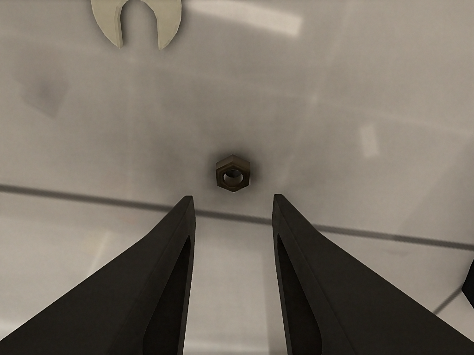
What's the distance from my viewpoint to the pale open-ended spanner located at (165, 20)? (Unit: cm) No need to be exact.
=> 8 centimeters
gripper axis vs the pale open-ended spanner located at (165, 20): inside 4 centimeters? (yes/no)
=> no
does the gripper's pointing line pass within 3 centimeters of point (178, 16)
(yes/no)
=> no
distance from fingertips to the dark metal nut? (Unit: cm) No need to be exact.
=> 1 centimeter
